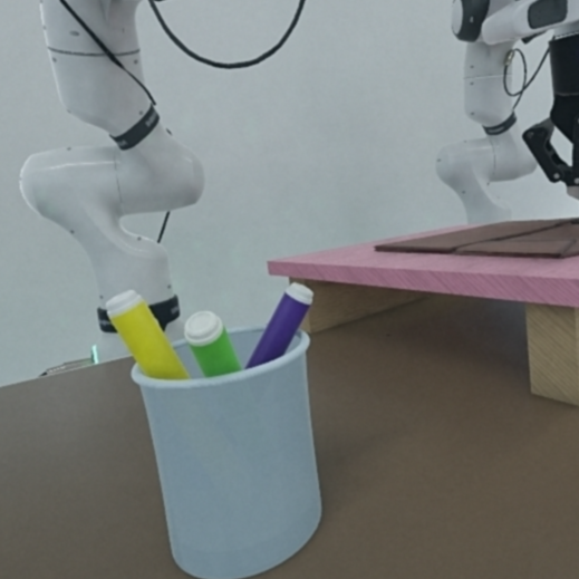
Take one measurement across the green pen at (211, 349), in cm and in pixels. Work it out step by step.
Physical size ≈ 3.1 cm
Edge pixels: (196, 312), (222, 374)
Apparent size = √((222 − 196)² + (374 − 312)²) = 67 px
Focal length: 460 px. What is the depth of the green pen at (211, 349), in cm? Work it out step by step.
Depth = focal length × physical size ÷ apparent size = 460 × 3.1 ÷ 67 = 21.3 cm
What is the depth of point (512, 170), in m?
1.091
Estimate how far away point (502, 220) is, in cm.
109.6
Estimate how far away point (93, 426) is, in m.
0.406
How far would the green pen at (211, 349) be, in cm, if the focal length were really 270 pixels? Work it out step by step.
Depth = focal length × physical size ÷ apparent size = 270 × 3.1 ÷ 67 = 12.5 cm
